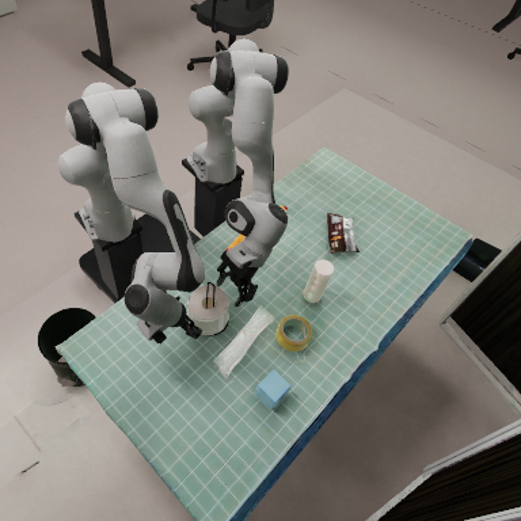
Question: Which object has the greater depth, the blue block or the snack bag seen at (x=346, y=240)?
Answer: Of the blue block and the snack bag seen at (x=346, y=240), the one sitting further away is the snack bag.

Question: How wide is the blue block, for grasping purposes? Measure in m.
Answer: The true width of the blue block is 0.09 metres.

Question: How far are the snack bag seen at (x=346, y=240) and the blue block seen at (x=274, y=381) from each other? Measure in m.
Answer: The 3D distance between the snack bag seen at (x=346, y=240) and the blue block seen at (x=274, y=381) comes to 0.63 metres.

